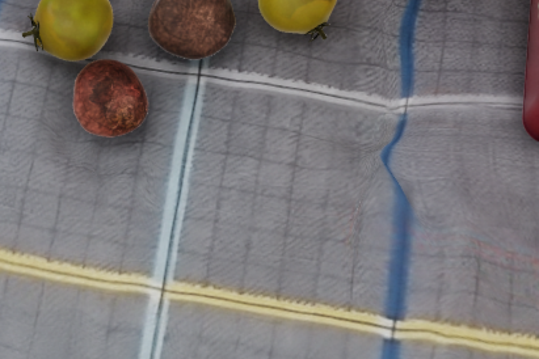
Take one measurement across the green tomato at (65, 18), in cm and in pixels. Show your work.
True span ≈ 3.7 cm
Endpoints: (36, 8), (109, 34)
Span in pixels = sqrt((109 - 36)^2 + (34 - 8)^2) = 77 px
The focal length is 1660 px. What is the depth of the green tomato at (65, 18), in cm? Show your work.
Distance from the camera = focal length * true span / span in pixels = 1660 * 3.7 / 77 = 79.8 cm
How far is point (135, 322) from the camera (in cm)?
74.6
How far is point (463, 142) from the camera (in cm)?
78.9
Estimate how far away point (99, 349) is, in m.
0.741
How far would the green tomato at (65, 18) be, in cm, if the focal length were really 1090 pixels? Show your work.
Distance from the camera = focal length * true span / span in pixels = 1090 * 3.7 / 77 = 52.4 cm
